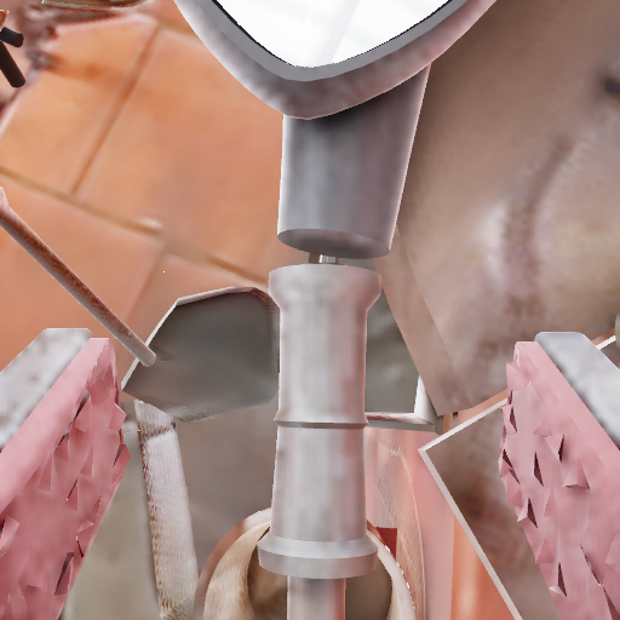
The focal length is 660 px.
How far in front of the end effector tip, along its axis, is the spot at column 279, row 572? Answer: 0.015 m
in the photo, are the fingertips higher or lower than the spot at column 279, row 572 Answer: higher
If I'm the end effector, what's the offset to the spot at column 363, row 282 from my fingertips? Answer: right: 0.008 m, up: 0.001 m, forward: 0.037 m
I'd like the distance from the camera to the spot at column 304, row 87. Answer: 0.094 m
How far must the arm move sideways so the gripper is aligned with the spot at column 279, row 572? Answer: left: 0.005 m
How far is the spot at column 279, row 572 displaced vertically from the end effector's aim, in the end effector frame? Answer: down: 0.037 m
